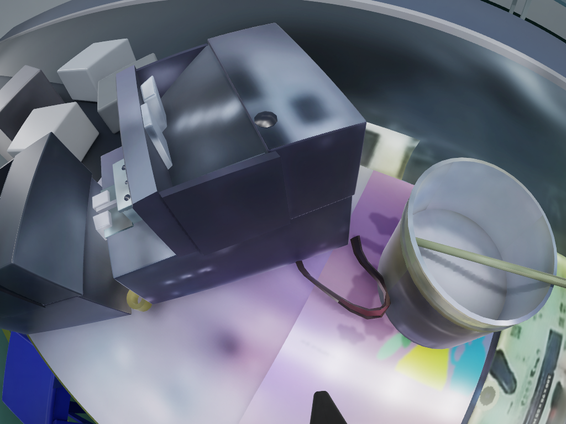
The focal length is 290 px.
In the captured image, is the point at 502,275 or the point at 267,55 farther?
the point at 502,275

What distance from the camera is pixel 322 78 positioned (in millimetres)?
157

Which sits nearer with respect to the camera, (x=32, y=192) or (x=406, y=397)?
(x=32, y=192)

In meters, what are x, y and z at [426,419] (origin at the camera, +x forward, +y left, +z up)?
(0.178, -0.124, -0.179)

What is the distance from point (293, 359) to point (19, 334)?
877mm

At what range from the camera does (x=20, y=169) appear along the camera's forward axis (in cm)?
16.3

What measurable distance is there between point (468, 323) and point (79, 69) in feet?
2.028

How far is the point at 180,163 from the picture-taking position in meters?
0.175

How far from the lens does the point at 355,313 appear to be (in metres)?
0.204

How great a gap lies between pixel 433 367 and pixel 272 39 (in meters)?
0.297

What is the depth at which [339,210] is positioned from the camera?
21.3 cm

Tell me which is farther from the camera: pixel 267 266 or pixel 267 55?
pixel 267 266

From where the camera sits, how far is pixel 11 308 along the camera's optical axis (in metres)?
0.157

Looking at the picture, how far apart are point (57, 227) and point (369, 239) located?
272mm

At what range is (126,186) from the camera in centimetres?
18.9

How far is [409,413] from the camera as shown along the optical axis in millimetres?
184

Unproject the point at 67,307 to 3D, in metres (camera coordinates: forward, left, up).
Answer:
(0.192, 0.189, -0.084)
